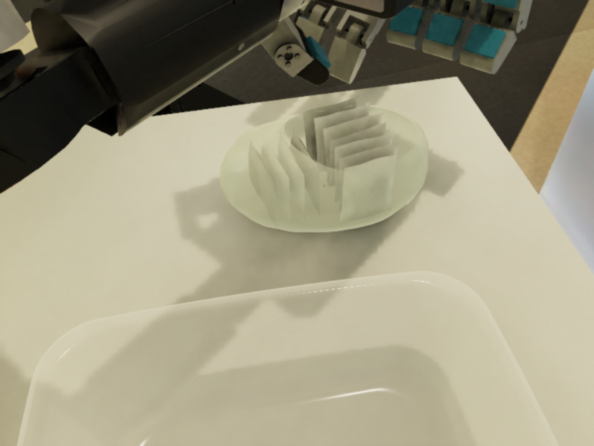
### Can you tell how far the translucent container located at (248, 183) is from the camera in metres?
0.405m

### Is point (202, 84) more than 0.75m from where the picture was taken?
yes

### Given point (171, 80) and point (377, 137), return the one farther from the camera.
point (377, 137)

